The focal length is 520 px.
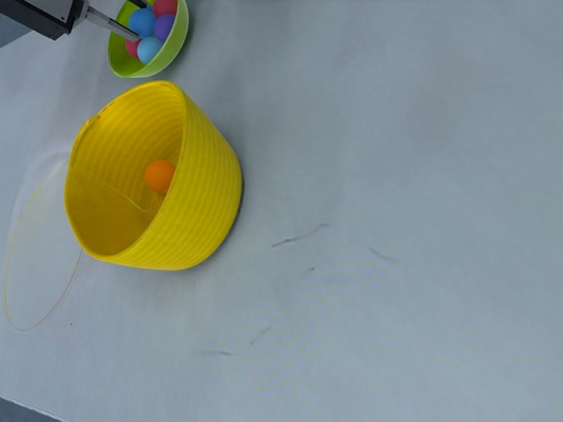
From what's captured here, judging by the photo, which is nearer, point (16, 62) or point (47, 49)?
point (47, 49)

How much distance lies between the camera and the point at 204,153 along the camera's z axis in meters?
0.516

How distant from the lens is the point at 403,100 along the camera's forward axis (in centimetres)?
48.3

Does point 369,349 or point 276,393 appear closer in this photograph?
point 369,349

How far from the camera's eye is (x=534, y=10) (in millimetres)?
428

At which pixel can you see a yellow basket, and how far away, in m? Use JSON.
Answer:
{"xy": [153, 127], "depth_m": 0.636}

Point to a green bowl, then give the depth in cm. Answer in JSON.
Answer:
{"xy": [116, 45], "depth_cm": 77.2}

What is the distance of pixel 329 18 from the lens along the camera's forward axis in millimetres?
571

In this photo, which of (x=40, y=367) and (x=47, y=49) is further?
(x=47, y=49)

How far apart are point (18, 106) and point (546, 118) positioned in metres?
0.978

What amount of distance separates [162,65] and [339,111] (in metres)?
0.300

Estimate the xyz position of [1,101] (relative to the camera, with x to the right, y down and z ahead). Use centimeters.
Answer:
(-59.2, -23.2, 110.5)

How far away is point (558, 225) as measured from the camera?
0.373 metres

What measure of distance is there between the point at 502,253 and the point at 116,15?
2.487ft

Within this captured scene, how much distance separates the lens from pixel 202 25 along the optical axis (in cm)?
71.8

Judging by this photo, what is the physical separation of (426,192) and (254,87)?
0.871ft

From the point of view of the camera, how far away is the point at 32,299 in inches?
31.56

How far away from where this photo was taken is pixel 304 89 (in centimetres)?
56.5

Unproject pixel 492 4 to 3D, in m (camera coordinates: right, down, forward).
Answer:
(0.183, -0.179, 0.453)
